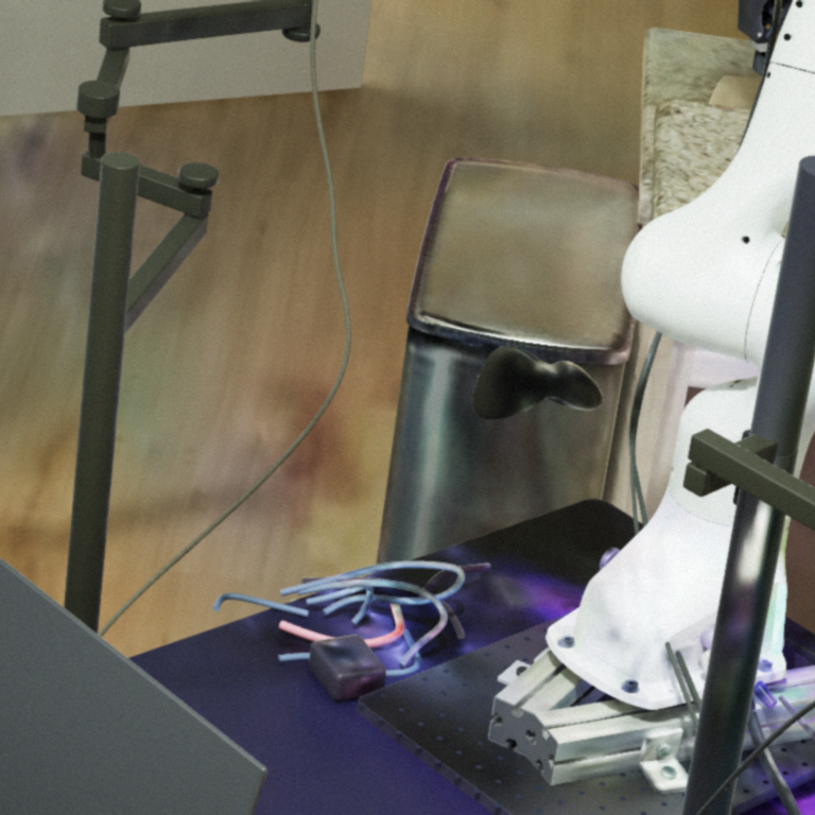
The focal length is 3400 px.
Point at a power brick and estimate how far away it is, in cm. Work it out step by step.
Position in the image: (332, 665)
Edges: (321, 684), (370, 648)
Apparent size = √((370 − 321)² + (684 − 648)²) = 61 px
Real size ≈ 5.5 cm
Distance from the camera = focal length × real size / apparent size = 3400 × 5.5 / 61 = 306.6 cm
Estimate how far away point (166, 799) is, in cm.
259.0
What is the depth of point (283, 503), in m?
4.767
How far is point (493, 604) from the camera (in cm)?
320.4
